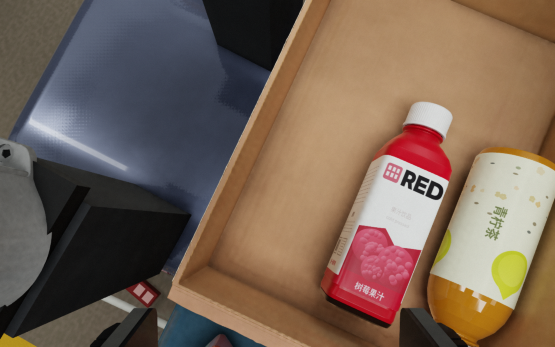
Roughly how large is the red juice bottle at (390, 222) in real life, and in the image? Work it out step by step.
Physical span ≈ 16.8 cm
Endpoints: (352, 314), (430, 128)
Span in the image = √((430 − 352)² + (314 − 128)²) = 202 px
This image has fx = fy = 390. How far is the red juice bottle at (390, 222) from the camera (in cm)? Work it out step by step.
Depth = focal length × physical span ÷ span in the image = 390 × 16.8 ÷ 202 = 32.4 cm
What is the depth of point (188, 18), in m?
0.886
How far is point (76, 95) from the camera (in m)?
0.855
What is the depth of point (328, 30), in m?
0.394
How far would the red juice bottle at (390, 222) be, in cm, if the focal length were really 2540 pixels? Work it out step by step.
Depth = focal length × physical span ÷ span in the image = 2540 × 16.8 ÷ 202 = 211.2 cm
